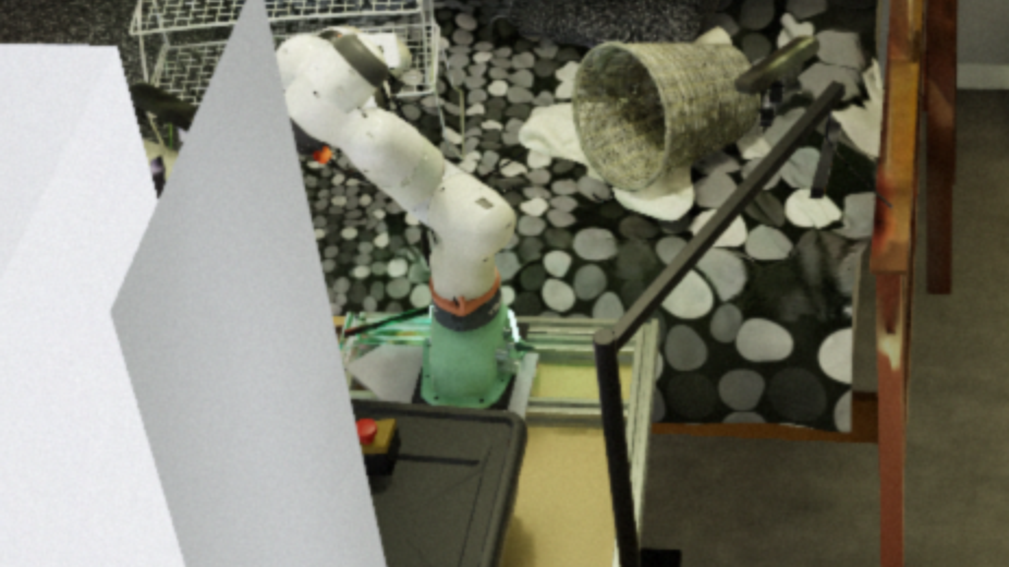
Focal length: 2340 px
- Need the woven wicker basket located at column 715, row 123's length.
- About 35 cm
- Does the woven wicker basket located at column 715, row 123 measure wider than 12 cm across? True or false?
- True
